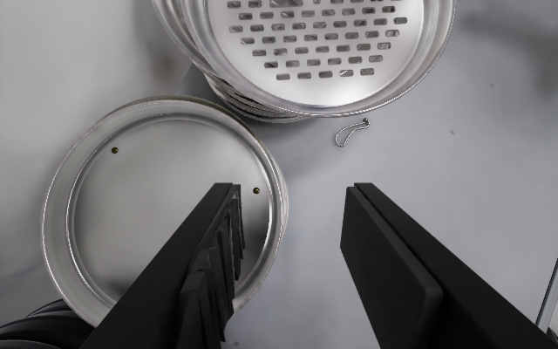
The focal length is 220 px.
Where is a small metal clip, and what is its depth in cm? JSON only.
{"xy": [366, 119], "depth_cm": 21.8}
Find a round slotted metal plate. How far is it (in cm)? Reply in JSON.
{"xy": [336, 94], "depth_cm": 12.4}
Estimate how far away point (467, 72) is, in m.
0.227
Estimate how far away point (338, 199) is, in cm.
21.5
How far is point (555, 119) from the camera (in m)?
0.222
